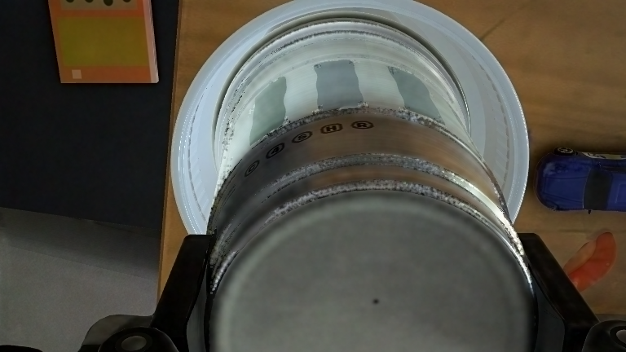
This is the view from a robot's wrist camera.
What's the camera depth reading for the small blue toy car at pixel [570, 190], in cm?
34.4 cm
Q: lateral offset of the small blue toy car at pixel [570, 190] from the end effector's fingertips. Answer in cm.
right by 12.5 cm
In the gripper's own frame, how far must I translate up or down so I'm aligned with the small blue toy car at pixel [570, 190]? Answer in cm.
down by 5.8 cm
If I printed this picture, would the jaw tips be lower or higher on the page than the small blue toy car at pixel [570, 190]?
lower
